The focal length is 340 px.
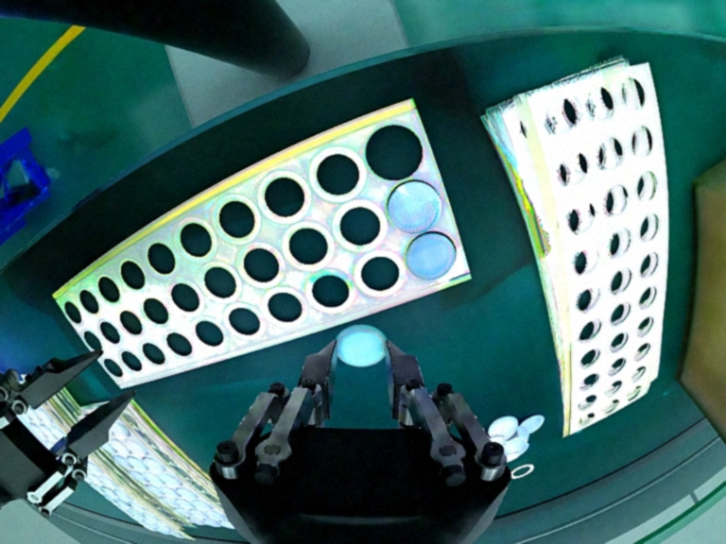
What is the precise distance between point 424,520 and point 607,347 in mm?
276

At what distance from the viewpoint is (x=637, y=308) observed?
229 millimetres

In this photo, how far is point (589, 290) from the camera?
0.732ft

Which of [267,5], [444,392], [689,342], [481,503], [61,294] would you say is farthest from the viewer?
[267,5]

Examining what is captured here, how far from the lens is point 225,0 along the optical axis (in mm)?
225

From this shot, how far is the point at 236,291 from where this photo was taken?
0.730 feet

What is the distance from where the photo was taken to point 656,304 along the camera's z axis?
22.8cm

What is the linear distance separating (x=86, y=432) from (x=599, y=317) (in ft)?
1.23

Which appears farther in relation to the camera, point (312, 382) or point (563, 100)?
point (563, 100)

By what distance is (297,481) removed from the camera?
0.271 ft

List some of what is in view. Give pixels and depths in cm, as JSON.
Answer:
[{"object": "small round disc", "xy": [359, 341], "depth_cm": 19.1}, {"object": "white perforated sheet", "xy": [546, 150], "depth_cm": 17.5}, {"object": "white holed sheet", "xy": [285, 162], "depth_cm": 18.5}]

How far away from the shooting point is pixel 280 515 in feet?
0.23

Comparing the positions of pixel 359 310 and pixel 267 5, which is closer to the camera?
pixel 359 310

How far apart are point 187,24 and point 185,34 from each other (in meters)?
0.02

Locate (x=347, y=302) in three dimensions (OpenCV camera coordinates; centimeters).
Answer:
(-1.0, 2.1, 22.5)

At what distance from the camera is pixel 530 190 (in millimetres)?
191

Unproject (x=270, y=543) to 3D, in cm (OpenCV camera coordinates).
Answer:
(-2.3, 6.7, 6.1)

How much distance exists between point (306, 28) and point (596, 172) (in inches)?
28.12
